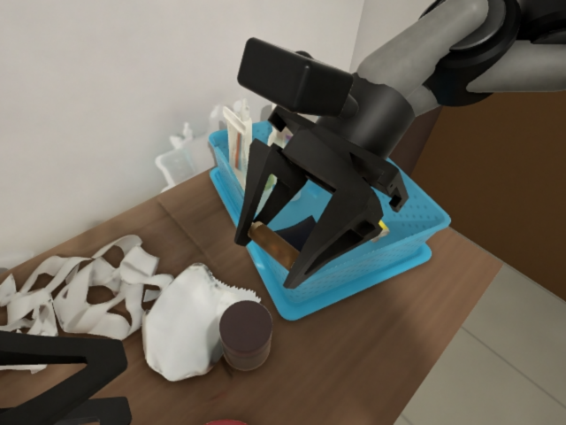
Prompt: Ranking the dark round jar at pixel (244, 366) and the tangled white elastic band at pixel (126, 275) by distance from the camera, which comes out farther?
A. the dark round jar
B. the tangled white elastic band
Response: B

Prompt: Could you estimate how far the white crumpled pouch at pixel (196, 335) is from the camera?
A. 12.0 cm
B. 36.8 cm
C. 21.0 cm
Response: B

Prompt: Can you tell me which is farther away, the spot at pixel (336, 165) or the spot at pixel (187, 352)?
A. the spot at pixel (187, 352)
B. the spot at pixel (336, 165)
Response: A

